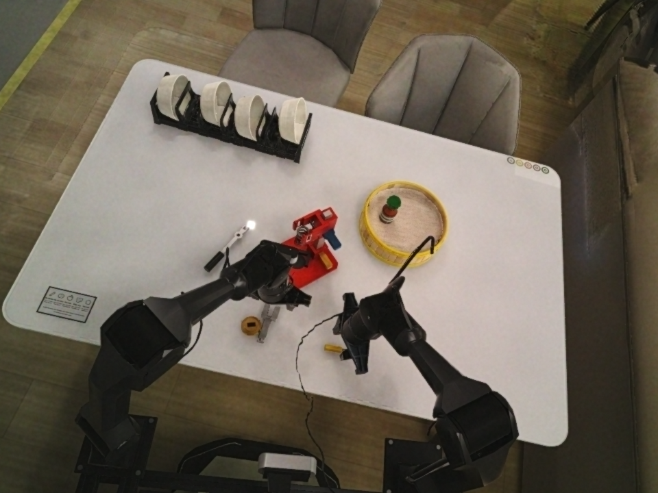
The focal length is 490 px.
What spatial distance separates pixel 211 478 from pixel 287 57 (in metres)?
1.439

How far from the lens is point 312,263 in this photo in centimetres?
117.2

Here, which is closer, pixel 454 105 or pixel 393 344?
pixel 393 344

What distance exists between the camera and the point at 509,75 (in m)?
1.405

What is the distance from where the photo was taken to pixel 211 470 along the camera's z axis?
134.2cm

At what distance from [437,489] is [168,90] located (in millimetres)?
1046

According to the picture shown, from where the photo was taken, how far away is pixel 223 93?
4.263 feet

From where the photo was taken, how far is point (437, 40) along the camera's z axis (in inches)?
55.33

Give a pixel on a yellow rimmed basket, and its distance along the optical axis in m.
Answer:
(393, 260), 1.192 m

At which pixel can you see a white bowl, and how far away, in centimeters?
[292, 121], 119.4 centimeters

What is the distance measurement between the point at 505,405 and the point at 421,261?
1.884 feet

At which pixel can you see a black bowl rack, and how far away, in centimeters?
(269, 137), 129.4 centimeters

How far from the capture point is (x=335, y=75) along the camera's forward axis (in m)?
1.839

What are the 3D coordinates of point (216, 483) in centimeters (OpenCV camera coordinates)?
(-22.3, 47.4, 99.3)

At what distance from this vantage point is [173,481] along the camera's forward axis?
0.984 meters

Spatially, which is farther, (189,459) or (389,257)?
(189,459)

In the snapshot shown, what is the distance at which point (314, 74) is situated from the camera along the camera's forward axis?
1819 millimetres

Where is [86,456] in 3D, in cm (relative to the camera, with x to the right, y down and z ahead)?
(-45.5, 39.5, 94.4)

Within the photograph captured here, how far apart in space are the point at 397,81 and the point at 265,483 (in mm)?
1108

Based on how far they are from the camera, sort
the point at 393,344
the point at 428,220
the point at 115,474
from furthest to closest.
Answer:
the point at 428,220
the point at 115,474
the point at 393,344
